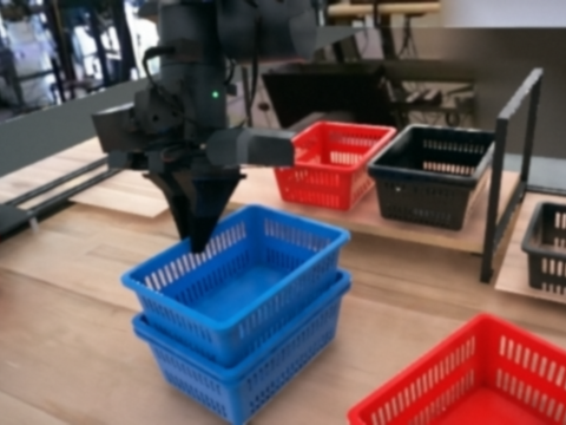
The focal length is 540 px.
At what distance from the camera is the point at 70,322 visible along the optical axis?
55.4 cm

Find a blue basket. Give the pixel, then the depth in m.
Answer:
[260, 285], 0.495 m

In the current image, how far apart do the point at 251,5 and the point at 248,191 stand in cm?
33.4

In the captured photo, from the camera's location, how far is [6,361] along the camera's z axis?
506 mm

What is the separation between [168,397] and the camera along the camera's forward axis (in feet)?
1.48

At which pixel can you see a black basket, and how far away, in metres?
[546,231], 0.588 metres

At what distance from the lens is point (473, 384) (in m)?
0.42

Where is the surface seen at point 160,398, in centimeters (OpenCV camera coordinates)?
(-10.1, 15.4, 44.9)

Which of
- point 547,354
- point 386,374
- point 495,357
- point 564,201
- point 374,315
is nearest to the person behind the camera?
point 547,354

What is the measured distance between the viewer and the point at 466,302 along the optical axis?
53.4 centimetres

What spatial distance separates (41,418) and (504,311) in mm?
423

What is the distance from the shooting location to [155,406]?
441 millimetres

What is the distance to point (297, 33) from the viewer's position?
0.41 m

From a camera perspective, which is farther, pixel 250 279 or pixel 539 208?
pixel 539 208

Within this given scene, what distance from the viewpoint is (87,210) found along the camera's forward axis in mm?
801

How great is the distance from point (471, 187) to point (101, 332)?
0.39m

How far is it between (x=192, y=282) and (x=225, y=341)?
112 mm

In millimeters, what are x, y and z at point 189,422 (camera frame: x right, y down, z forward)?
(-74, 164, 424)

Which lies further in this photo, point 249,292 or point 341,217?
point 341,217
